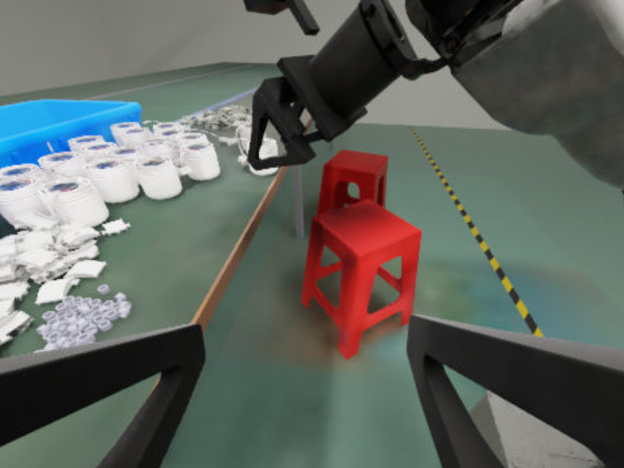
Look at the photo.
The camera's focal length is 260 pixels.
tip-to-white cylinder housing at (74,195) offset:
11.8 inches to the left; 1.6 inches up; 10.1 inches forward.
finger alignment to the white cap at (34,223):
13.5 inches to the left; 0.3 inches up.
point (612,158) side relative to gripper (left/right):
Right.
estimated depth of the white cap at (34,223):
12.5 inches.
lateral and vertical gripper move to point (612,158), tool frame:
10.8 inches to the right; 2.9 inches up.
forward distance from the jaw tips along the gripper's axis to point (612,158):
7.3 inches.
